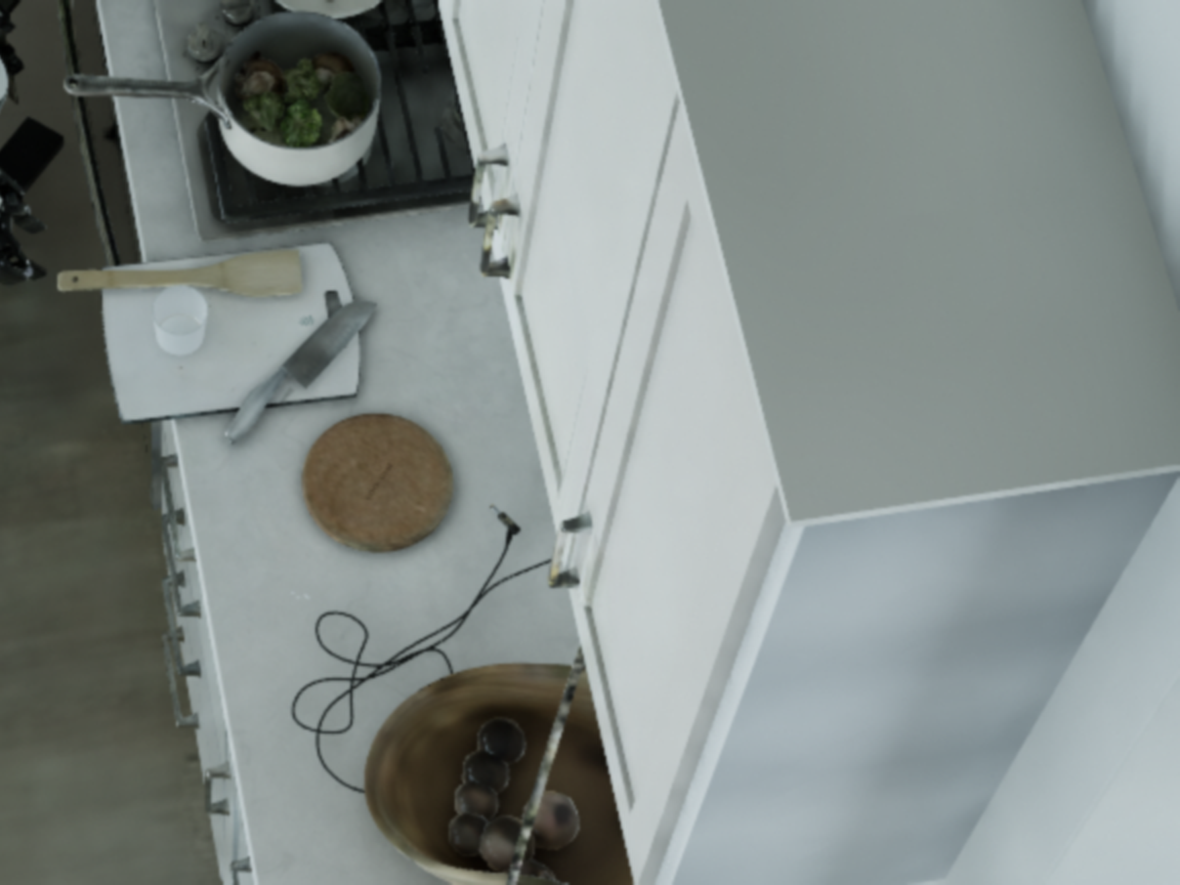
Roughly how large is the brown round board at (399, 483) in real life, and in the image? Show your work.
True size ~ 18.2 cm
Edge pixels: (301, 483), (452, 483)
Size in pixels = 452 - 301 = 151 px
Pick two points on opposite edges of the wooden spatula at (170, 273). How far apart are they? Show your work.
True size ~ 29.7 cm
Edge pixels: (59, 273), (301, 273)
Size in pixels = 301 - 59 = 242 px
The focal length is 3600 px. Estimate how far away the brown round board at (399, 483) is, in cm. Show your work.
Distance from the camera = focal length * true size / size in pixels = 3600 * 18.2 / 151 = 433.9 cm
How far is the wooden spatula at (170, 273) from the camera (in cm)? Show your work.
Distance from the camera = focal length * true size / size in pixels = 3600 * 29.7 / 242 = 441.8 cm
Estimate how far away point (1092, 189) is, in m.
2.78
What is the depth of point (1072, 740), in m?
3.15
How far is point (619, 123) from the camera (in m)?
3.16
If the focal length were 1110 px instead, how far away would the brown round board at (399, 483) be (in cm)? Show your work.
Distance from the camera = focal length * true size / size in pixels = 1110 * 18.2 / 151 = 133.8 cm
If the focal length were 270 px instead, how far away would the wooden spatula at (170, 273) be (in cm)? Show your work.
Distance from the camera = focal length * true size / size in pixels = 270 * 29.7 / 242 = 33.1 cm
